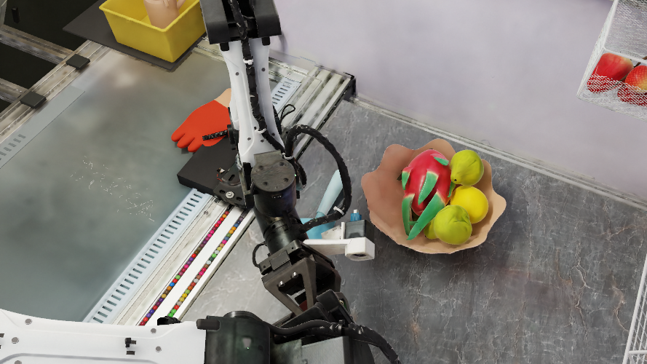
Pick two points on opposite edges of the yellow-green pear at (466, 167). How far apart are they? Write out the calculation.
Real size ~ 6.5 cm
Endpoints: (466, 149), (466, 185)
Size in the image = 185 - 149 = 36 px
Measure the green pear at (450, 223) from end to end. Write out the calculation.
Real size ~ 6.8 cm
Endpoints: (433, 219), (472, 229)
Size in the image = sqrt((472 - 433)**2 + (229 - 219)**2) = 40 px
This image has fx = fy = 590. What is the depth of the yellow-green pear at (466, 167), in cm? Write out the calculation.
Depth = focal length * real size / size in the image = 590 * 6.5 / 36 = 106.5 cm
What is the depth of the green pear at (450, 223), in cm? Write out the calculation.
Depth = focal length * real size / size in the image = 590 * 6.8 / 40 = 100.3 cm
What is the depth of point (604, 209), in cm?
111.8
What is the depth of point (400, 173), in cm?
110.4
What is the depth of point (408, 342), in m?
0.937
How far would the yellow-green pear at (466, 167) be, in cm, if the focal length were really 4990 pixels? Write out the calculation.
Depth = focal length * real size / size in the image = 4990 * 6.5 / 36 = 901.0 cm
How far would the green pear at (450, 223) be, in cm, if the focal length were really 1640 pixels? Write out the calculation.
Depth = focal length * real size / size in the image = 1640 * 6.8 / 40 = 278.8 cm
